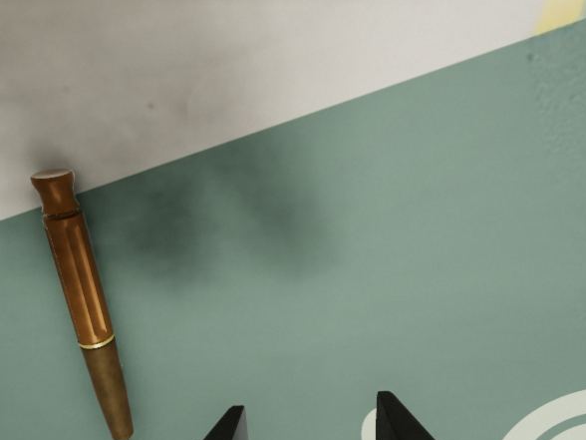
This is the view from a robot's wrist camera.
For pointing straight at the small brown screwdriver located at <74, 250>, is the needed shift up or down in the camera frame? -> It's up.
In the image from the wrist camera, what shift lines the gripper up on point <413, 191>? In inches, please. -> 1.1 inches to the right and 1.7 inches up, then it's aligned.
My fingers vs the small brown screwdriver located at <74, 250>: how far apart, left to right? In inches, please. -> My estimate is 2.3 inches to the left.
Is point <129, 289> on the gripper's line, within 1 inch? -> No.
so is point <219, 393> left of the tool tip or what -> Yes.
How far must the jaws travel forward to reach the level of the small brown screwdriver located at <74, 250>? In inches, please. -> 1.0 inches more.
distance from camera to point <413, 191>? In inches, please. -> Roughly 4.9 inches from the viewpoint.
Is point <219, 393> beyond where the jaws end up after a 0.8 inches advance along their pointing direction? -> Yes.
